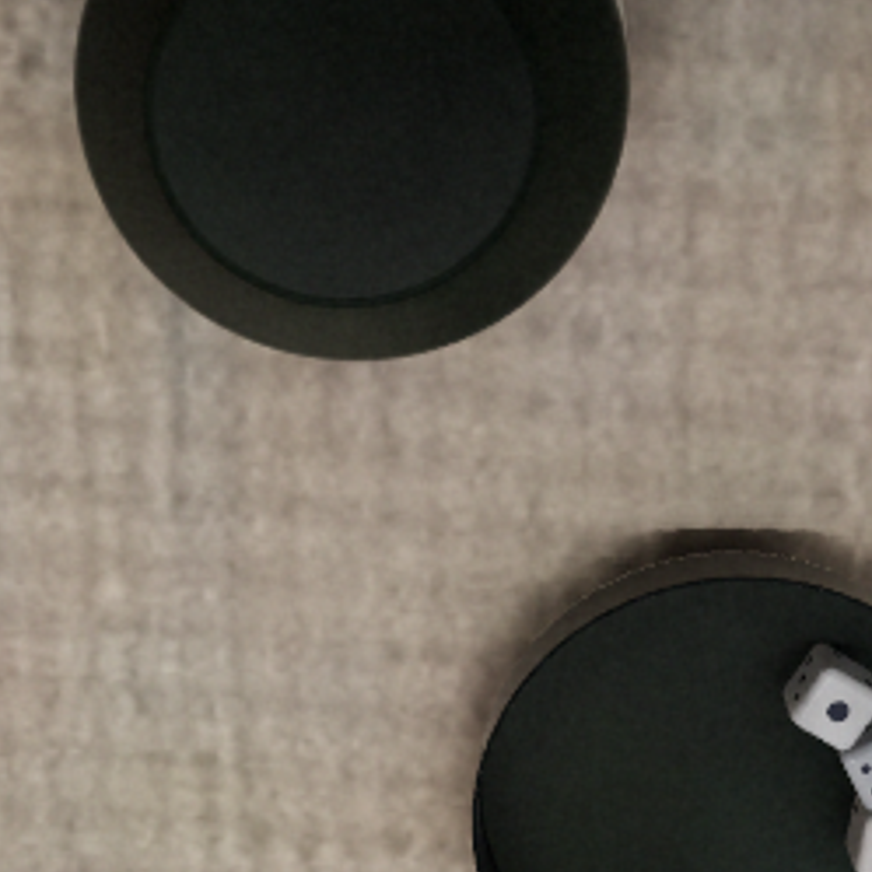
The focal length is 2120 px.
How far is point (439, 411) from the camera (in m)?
0.332
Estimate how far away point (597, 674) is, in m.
0.340
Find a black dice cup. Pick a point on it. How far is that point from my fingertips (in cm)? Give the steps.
Where the fingertips would meet: at (502, 728), depth ≈ 15.4 cm
Black dice cup: at (397, 166), depth ≈ 25.4 cm
Forward = object depth - fingertip depth = 25.4 - 15.4 = 10.0 cm
Right of the fingertips ≈ -1.2 cm
Down from the fingertips ≈ -5.0 cm
Distance = sqrt(forward^2 + right^2 + down^2) = sqrt(10.0^2 + (-1.2)^2 + (-5.0)^2) = 11.2 cm
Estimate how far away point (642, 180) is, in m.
0.322
